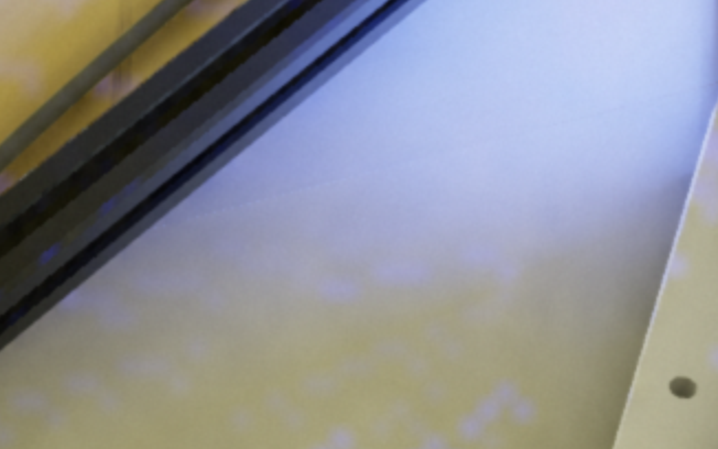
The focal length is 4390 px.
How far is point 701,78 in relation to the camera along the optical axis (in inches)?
39.65

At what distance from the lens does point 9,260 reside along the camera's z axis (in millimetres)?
915

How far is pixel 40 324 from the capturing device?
3.053 ft

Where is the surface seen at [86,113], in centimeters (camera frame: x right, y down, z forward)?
(-6.1, -2.5, 98.5)

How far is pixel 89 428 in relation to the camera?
91.2 centimetres

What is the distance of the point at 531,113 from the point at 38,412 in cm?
14.7

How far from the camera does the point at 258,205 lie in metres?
0.962

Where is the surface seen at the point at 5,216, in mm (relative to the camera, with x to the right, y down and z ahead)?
(-75, -2, 923)

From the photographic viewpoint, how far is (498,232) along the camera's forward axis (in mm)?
966

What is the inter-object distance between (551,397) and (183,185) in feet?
0.307

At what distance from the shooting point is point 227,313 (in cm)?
93.9

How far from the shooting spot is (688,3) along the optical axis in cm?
102.4

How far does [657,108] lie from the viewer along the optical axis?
998 mm

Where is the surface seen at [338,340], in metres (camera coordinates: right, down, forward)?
(-0.004, 0.025, 0.938)
